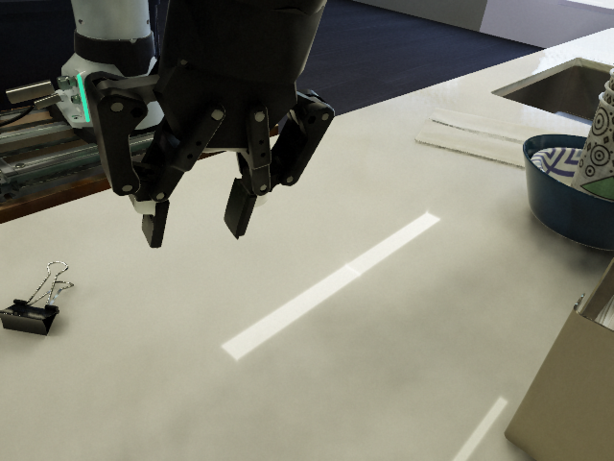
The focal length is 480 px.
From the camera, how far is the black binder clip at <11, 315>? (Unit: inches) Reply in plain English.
Measured from the camera, the black binder clip at <11, 315> is 12.9 inches away.

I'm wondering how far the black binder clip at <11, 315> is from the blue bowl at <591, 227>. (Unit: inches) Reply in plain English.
The black binder clip at <11, 315> lies at a distance from the blue bowl at <591, 227> of about 20.1 inches.

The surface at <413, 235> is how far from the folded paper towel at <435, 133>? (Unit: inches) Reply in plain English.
The vector from the folded paper towel at <435, 133> to the surface at <413, 235> has a length of 11.4 inches.

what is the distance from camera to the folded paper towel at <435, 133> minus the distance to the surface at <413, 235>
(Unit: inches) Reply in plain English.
How much farther the folded paper towel at <435, 133> is than the surface at <413, 235> from the camera: 9.1 inches.

